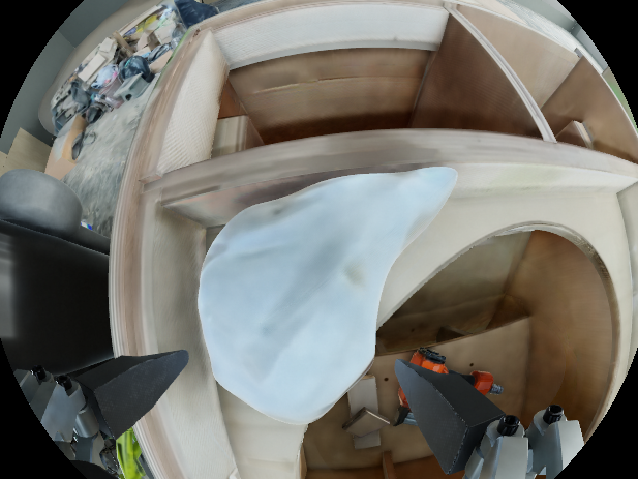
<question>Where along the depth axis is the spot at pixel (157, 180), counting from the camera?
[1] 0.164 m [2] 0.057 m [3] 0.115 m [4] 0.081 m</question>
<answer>[3]</answer>
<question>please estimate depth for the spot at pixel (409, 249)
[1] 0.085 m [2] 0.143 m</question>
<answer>[2]</answer>
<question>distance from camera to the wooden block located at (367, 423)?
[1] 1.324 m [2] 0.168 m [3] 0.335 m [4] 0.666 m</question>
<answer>[3]</answer>
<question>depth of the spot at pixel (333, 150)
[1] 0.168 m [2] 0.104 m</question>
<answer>[2]</answer>
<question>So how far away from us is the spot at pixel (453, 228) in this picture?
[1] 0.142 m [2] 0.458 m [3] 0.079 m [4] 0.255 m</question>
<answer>[1]</answer>
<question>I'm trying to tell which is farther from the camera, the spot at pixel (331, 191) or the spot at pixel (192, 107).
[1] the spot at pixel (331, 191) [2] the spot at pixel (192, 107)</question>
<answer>[2]</answer>
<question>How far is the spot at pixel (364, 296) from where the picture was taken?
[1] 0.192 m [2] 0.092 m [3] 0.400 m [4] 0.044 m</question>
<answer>[2]</answer>
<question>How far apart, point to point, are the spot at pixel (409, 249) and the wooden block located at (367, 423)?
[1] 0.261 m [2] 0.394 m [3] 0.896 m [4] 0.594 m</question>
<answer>[2]</answer>
